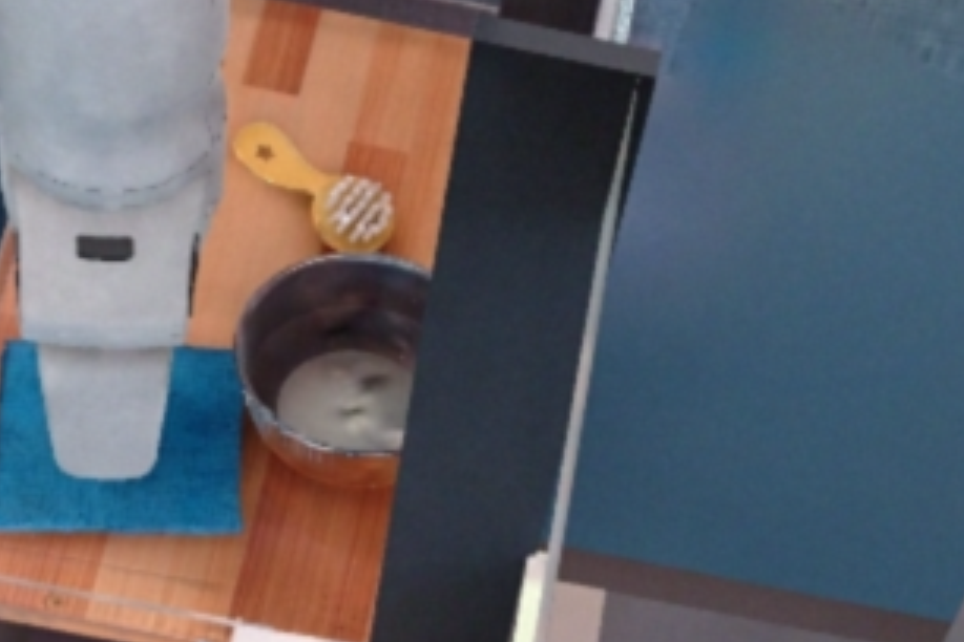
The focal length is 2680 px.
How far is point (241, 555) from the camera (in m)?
1.183
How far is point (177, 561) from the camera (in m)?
1.175
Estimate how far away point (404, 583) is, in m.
1.102
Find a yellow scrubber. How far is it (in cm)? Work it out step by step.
Location: (341, 199)
Opposite edges: (233, 150), (390, 233)
Span in pixels = √((390 − 233)² + (233 − 150)²) = 178 px
Actual span ≈ 9.1 cm
Depth = focal length × actual span / span in pixels = 2680 × 9.1 / 178 = 137.0 cm
